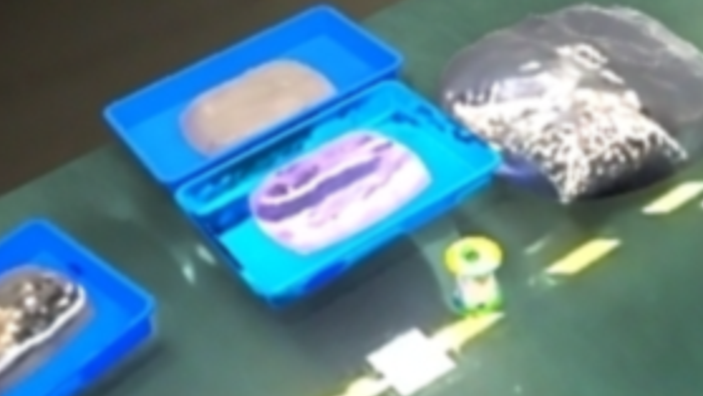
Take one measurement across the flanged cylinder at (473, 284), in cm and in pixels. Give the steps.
Physical size ≈ 10.5 cm
Endpoints: (473, 237), (473, 317)
Size in pixels = 317 − 237 = 80 px
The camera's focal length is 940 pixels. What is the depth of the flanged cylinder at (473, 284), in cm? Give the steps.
Distance = focal length × physical size / size in pixels = 940 × 10.5 / 80 = 123.4 cm
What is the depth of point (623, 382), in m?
1.117
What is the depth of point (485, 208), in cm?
136.5
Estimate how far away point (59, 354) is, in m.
1.291
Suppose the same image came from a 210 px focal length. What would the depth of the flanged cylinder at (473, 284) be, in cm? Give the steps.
Distance = focal length × physical size / size in pixels = 210 × 10.5 / 80 = 27.6 cm
